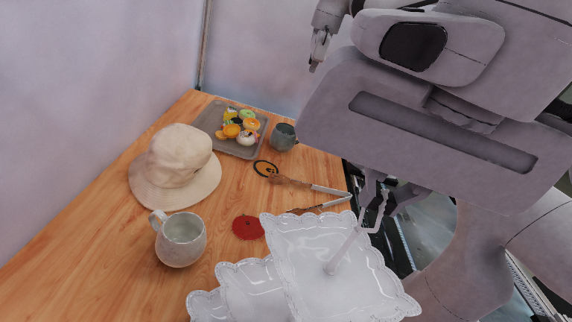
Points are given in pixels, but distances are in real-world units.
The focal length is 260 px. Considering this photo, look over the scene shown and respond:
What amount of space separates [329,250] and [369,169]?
0.485 feet

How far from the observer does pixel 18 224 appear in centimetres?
45.3

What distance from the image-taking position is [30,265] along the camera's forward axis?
458 mm

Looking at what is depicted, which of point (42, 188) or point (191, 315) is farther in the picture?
point (42, 188)

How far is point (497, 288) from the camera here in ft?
1.343

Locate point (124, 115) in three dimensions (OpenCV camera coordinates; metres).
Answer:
(-0.427, -0.119, 0.688)

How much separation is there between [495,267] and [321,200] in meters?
0.471

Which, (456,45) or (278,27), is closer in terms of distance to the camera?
(456,45)

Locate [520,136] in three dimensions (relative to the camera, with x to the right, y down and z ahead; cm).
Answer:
(15.9, -1.6, 17.7)

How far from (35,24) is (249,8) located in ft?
2.703

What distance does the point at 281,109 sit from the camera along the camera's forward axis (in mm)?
1294

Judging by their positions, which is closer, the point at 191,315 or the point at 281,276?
the point at 281,276

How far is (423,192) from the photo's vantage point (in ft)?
0.721

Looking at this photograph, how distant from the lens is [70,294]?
1.455 feet

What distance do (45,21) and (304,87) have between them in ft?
3.130

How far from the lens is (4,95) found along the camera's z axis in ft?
1.199

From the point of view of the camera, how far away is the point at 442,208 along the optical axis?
3.328 ft
